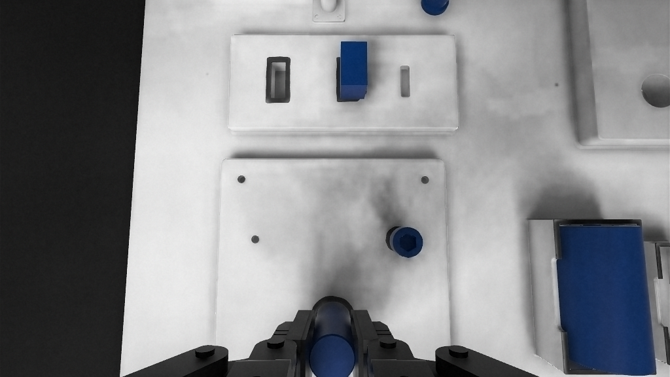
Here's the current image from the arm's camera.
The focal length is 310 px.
**Question:** From the hand camera, give the small blue fastener at column 404, row 245's vertical offset from the gripper centerline.
**Answer:** up: 3.7 cm

**Question:** Looking at this photo, what's the depth of the small blue fastener at column 404, row 245?
**Answer:** 13.6 cm

**Question:** Give the lateral move that would center the gripper on the small blue fastener at column 404, row 245.
**Answer:** right: 3.1 cm

